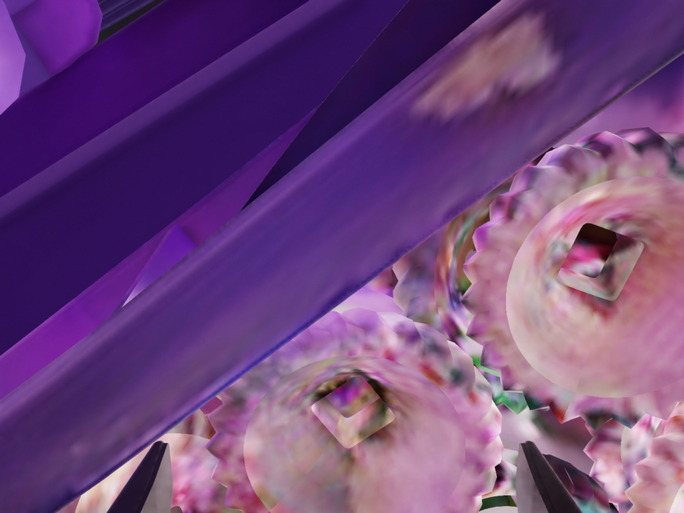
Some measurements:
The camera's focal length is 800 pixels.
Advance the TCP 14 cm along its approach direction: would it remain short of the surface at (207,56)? no
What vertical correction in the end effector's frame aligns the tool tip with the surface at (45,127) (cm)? up by 5.5 cm
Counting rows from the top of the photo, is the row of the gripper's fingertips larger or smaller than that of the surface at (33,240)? larger
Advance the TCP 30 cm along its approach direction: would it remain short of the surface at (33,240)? no
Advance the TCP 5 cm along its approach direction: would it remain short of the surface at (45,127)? yes
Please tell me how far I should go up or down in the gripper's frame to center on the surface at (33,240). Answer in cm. down by 2.1 cm
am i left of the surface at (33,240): no
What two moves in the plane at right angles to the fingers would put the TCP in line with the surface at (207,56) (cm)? left by 3.7 cm / up by 7.4 cm
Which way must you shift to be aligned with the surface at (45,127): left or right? left
